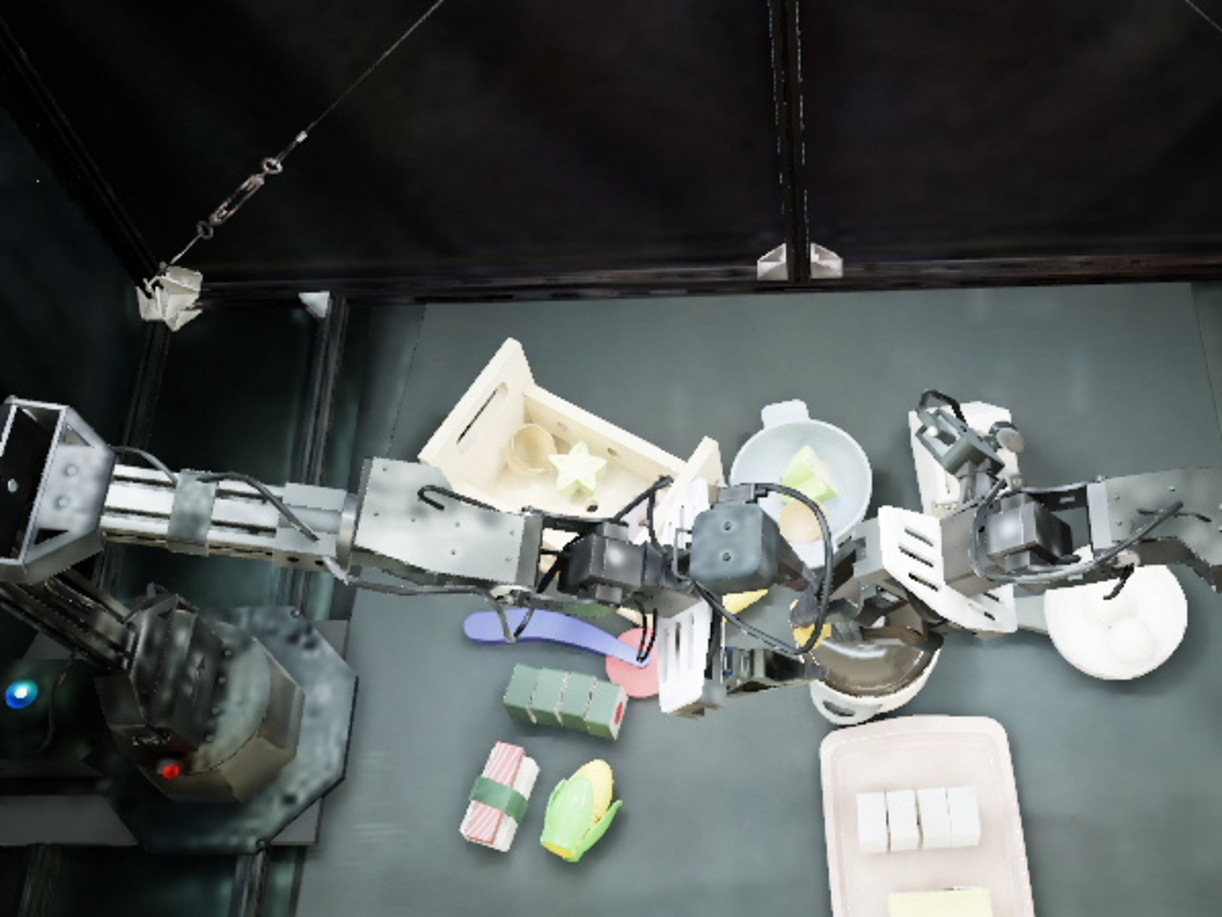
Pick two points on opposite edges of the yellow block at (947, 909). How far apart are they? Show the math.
Actual size ≈ 7.4 cm
Edge pixels: (890, 914), (990, 906)
Size in the image = sqrt((990 - 890)^2 + (914 - 906)^2) = 100 px
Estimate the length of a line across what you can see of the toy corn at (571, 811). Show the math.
Actual size ≈ 5.7 cm
Edge pixels: (559, 847), (584, 773)
Size in the image = sqrt((584 - 559)^2 + (847 - 773)^2) = 78 px
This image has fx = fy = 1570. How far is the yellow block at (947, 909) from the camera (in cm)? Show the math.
Distance from the camera = focal length * actual size / size in the image = 1570 * 7.4 / 100 = 116.2 cm
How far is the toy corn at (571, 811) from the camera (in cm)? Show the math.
Distance from the camera = focal length * actual size / size in the image = 1570 * 5.7 / 78 = 114.7 cm
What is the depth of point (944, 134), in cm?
130.3
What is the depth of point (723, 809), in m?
1.239
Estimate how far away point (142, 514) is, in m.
0.900
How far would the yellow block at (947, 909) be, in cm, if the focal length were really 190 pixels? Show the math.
Distance from the camera = focal length * actual size / size in the image = 190 * 7.4 / 100 = 14.1 cm
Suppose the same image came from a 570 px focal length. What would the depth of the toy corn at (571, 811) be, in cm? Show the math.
Distance from the camera = focal length * actual size / size in the image = 570 * 5.7 / 78 = 41.7 cm
